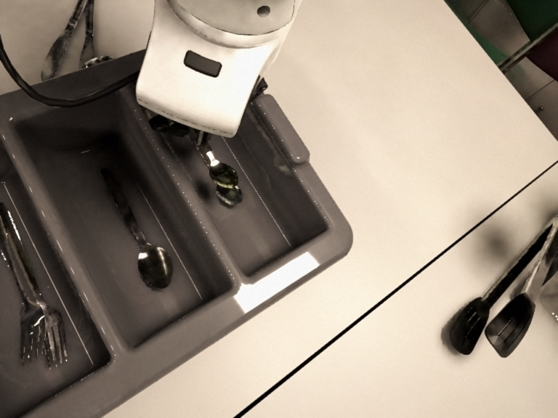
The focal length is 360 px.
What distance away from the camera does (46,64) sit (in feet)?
1.593

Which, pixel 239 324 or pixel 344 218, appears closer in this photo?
pixel 239 324

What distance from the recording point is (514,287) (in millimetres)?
550

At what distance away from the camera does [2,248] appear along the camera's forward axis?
1.313 ft

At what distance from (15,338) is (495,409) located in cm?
59.4

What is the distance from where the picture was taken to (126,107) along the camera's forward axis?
40.5cm

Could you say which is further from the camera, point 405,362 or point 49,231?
point 405,362

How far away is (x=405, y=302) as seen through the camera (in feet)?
1.647

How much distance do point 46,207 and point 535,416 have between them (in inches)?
26.02

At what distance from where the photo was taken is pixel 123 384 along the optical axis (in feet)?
1.017

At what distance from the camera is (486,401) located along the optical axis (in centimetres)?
48.6

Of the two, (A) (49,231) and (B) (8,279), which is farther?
(B) (8,279)

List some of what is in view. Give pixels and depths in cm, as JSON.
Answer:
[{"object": "utensil", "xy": [155, 259], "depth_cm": 43.5}, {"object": "fork", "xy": [16, 244], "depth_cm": 40.4}]

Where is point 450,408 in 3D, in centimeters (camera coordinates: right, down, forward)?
(22.6, 26.3, 47.3)

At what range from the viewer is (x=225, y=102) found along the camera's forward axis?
216mm

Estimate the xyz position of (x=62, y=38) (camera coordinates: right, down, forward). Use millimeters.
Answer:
(-302, -239, 500)

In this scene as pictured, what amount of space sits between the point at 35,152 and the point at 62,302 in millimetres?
167

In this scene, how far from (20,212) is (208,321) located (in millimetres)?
265
